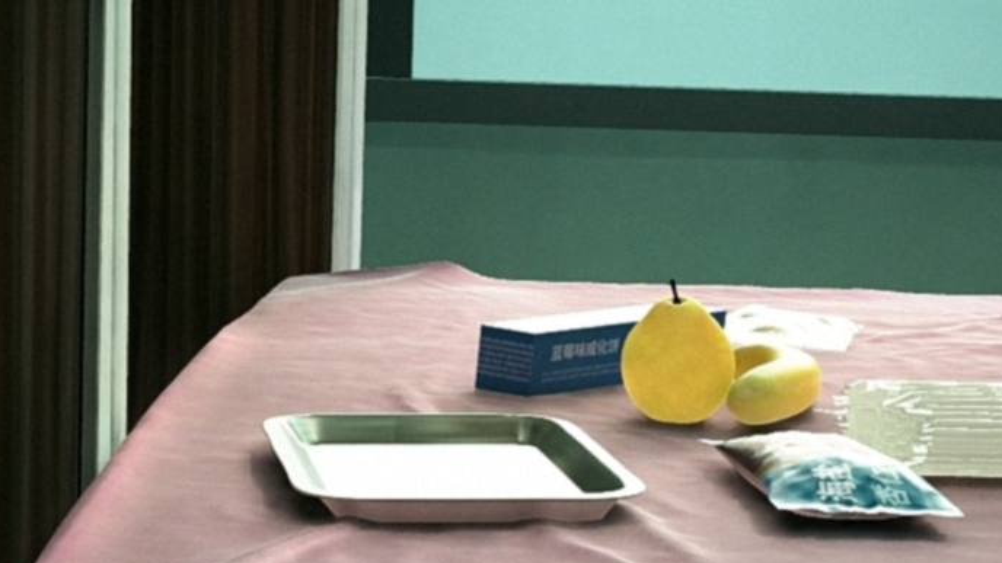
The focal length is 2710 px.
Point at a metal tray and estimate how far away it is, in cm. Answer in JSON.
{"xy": [312, 451], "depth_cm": 158.5}
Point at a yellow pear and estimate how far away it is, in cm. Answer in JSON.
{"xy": [670, 349], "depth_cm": 171.6}
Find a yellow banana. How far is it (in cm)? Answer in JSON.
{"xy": [791, 374], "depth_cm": 175.6}
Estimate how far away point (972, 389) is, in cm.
157.8
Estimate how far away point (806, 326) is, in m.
2.11
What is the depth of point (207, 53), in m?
2.47
